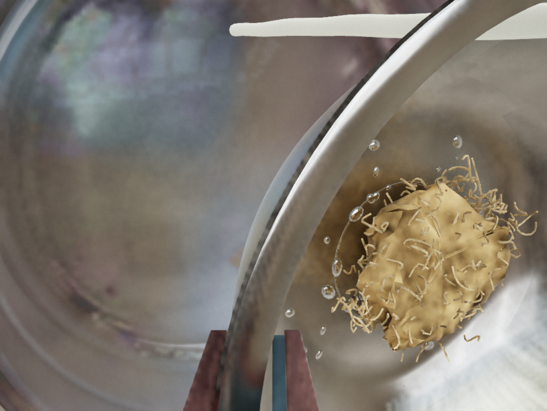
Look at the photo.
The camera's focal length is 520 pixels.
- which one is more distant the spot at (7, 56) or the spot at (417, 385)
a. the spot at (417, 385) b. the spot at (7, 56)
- b.
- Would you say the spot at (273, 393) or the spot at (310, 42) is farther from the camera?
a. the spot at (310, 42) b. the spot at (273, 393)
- a.
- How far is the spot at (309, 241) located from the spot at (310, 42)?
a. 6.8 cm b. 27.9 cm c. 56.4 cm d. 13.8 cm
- b.
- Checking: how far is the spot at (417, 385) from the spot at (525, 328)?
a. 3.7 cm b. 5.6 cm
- b.
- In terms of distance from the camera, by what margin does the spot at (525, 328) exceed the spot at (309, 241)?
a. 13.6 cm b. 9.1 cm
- a.
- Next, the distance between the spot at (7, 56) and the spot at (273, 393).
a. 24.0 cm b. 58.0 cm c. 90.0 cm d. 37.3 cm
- a.
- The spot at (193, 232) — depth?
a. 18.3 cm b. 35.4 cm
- b.
